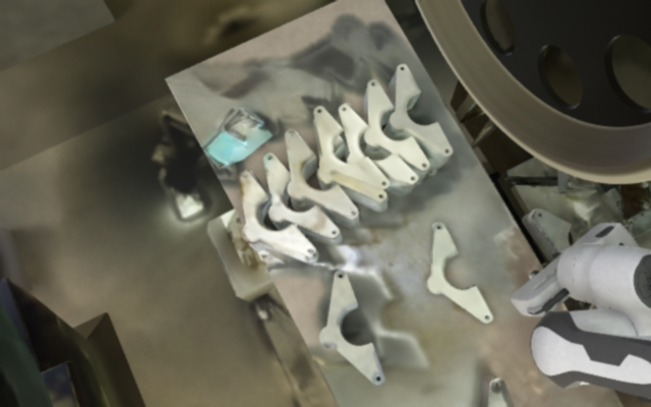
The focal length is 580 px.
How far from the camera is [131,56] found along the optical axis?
2.069 m

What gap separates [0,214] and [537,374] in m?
1.742

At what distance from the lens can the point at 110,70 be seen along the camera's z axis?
2057 mm

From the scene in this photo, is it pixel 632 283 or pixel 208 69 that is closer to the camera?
pixel 632 283

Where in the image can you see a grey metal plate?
[558,237]

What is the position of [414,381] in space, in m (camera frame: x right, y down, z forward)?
(0.157, 0.313, 1.025)

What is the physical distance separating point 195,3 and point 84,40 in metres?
0.418

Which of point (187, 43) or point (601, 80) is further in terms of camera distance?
point (187, 43)

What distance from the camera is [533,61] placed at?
2.645 feet

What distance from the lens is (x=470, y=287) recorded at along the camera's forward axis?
105.5cm

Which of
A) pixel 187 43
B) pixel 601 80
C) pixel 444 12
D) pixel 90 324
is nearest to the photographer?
pixel 601 80

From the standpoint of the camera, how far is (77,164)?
1.975 meters

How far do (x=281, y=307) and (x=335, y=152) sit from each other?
90.5 centimetres

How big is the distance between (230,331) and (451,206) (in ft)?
3.279

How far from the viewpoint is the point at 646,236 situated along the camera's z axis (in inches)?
44.15

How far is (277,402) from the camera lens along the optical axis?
1787 millimetres

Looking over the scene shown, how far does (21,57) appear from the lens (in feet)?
6.720

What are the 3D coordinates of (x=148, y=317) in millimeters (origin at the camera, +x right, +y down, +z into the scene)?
(-566, 365, 1852)
